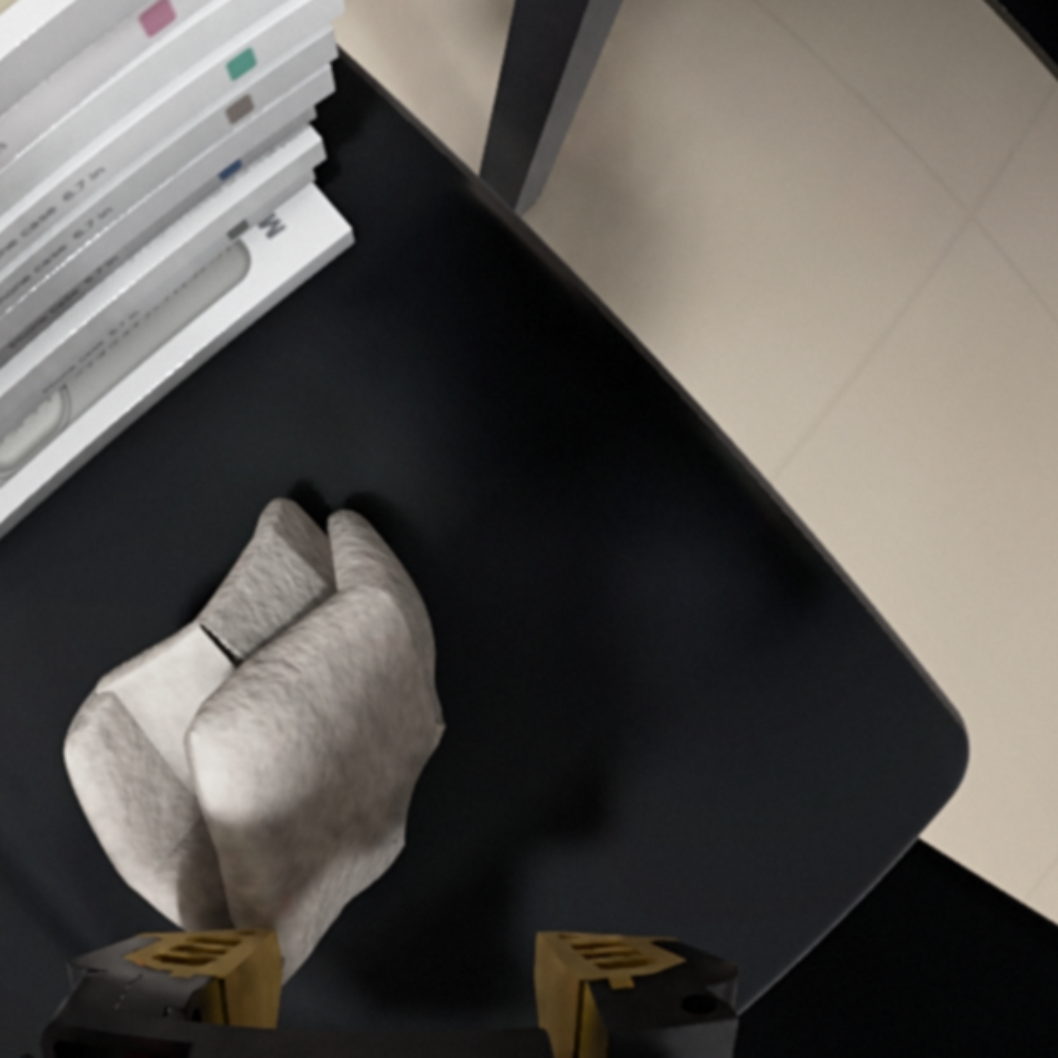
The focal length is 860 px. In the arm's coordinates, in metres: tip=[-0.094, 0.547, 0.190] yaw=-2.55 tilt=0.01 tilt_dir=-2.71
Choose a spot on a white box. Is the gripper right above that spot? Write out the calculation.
White box: at (80, 223)
Spot straight below the gripper: (408, 813)
Gap right in the picture ~ -0.080 m
Gap up in the picture ~ 0.174 m
Picture right, in the arm's axes = (cos(yaw), sin(yaw)) = (cos(-2.55), sin(-2.55)) = (-0.830, -0.558)
Picture up, in the arm's axes = (-sin(yaw), cos(yaw)) = (0.558, -0.830)
Move = gap right * picture right + gap up * picture up = -0.080 * (-0.830, -0.558) + 0.174 * (0.558, -0.830) = (0.163, -0.100) m
Goal = tip + move = (-0.094, 0.547) + (0.163, -0.100) = (0.069, 0.447) m
Distance to move = sqrt(0.163**2 + (-0.100)**2) = 0.191 m
Lined up (within 0.02 m)? 0.191 >= 0.02, so no
